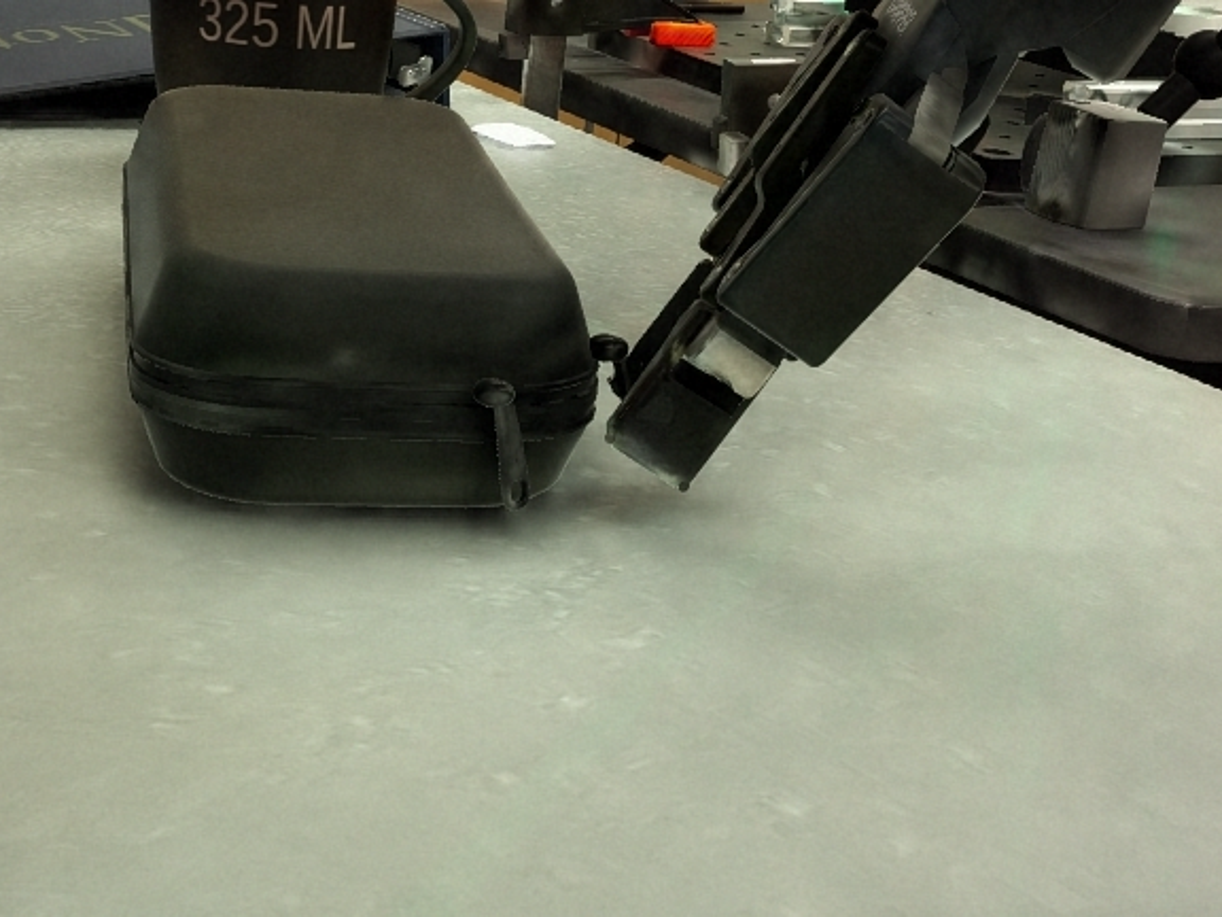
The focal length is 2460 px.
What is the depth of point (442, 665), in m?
0.48
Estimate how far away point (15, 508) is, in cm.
53.8
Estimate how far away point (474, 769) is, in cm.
43.6
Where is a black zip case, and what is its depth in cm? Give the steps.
Position in the image: (274, 323)
Opposite edges: (125, 292), (581, 301)
Span in the image = sqrt((581 - 125)^2 + (301 - 292)^2) = 456 px
Actual span ≈ 10.7 cm
Distance from the camera = focal length * actual span / span in the image = 2460 * 10.7 / 456 = 57.7 cm
